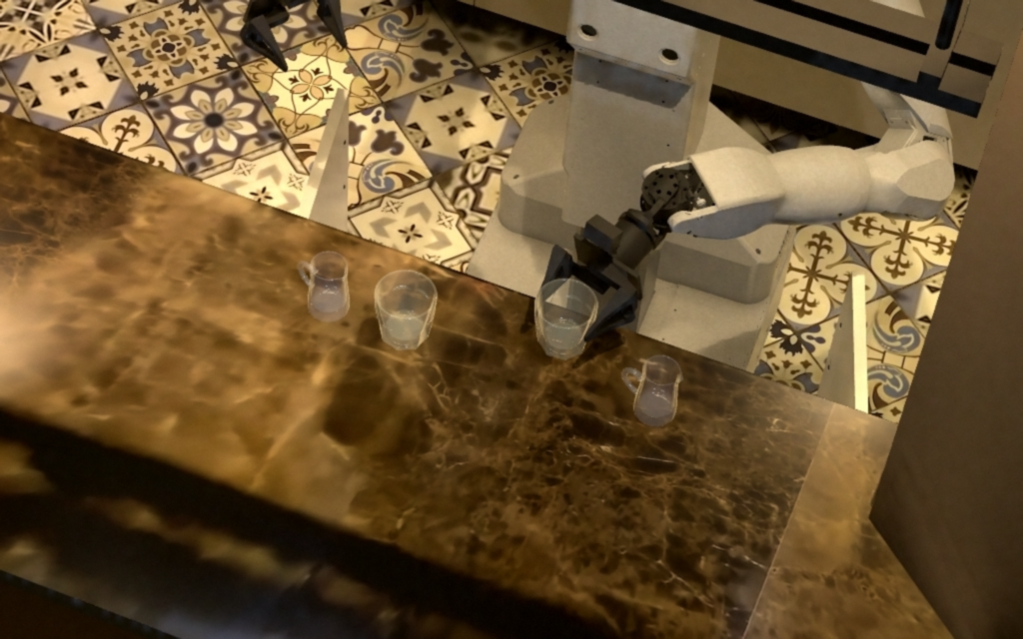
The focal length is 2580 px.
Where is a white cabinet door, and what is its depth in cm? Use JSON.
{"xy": [846, 352], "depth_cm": 371.5}
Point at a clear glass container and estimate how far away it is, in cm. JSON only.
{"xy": [666, 378], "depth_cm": 325.3}
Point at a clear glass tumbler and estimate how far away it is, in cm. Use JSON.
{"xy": [559, 323], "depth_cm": 330.2}
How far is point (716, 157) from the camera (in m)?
3.349
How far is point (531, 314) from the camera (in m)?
3.360
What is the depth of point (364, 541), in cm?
313.5
